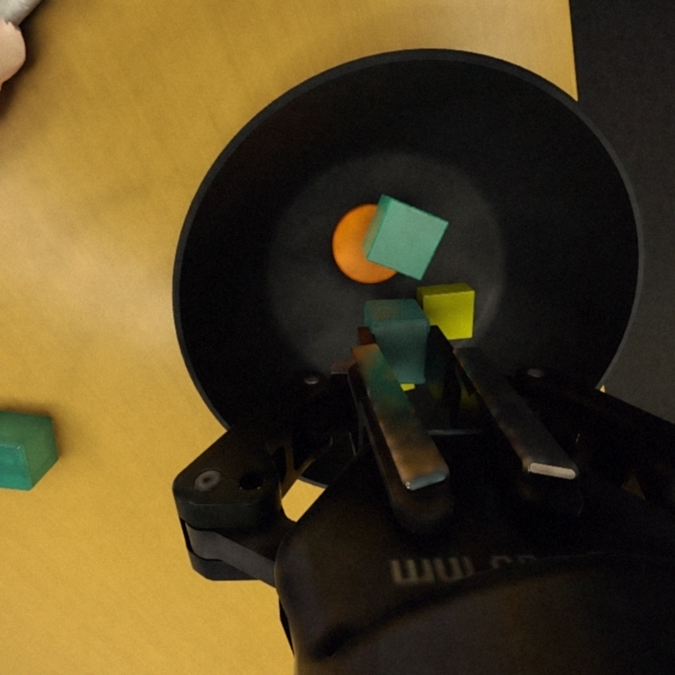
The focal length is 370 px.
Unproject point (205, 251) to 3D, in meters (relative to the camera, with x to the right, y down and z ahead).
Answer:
(-0.051, -0.033, 0.142)

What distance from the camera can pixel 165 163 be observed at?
17.5 centimetres

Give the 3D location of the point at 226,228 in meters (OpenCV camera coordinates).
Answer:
(-0.046, -0.045, 0.151)

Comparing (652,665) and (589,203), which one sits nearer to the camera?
(652,665)

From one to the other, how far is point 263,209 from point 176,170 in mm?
48

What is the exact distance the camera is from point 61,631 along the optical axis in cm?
33.3

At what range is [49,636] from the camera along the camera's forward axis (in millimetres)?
336

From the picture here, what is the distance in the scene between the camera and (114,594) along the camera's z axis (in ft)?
1.02

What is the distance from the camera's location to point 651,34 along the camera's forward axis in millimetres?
971

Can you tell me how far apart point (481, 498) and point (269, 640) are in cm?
37.7

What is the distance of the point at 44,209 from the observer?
18.2 cm

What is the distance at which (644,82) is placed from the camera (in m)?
1.01

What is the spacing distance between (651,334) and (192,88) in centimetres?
169.1

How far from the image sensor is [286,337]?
20.8 cm

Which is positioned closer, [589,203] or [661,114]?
[589,203]

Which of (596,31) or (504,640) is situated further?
(596,31)
